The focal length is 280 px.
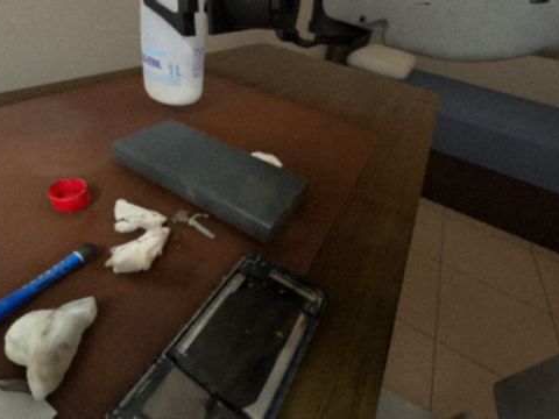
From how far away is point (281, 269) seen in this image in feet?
0.748

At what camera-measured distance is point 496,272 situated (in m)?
1.486

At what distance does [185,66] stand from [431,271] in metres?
1.398

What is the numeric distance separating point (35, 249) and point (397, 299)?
0.297m

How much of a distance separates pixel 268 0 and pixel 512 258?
1.847 meters

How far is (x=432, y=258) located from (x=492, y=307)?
0.282 meters

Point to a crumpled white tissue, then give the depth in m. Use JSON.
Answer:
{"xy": [36, 334], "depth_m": 0.137}

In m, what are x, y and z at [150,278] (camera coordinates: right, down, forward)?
(-0.100, 0.053, 0.202)

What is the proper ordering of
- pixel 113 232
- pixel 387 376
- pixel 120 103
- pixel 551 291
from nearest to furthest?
pixel 113 232, pixel 120 103, pixel 387 376, pixel 551 291

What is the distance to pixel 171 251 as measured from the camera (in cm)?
22.5

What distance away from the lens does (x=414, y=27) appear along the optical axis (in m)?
0.243

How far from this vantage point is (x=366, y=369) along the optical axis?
7.72 inches

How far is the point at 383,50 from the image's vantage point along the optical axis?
1.934m

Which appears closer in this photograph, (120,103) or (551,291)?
(120,103)

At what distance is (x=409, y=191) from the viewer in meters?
0.390

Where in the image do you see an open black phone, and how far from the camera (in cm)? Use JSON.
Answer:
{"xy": [275, 311], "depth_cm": 19.8}

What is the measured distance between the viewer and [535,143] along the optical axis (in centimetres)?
152.6

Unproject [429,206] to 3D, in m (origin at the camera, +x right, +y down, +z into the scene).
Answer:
(0.888, -0.019, 1.815)

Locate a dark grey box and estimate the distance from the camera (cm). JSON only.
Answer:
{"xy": [172, 165], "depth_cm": 26.9}

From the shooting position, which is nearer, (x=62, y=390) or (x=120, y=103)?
(x=62, y=390)
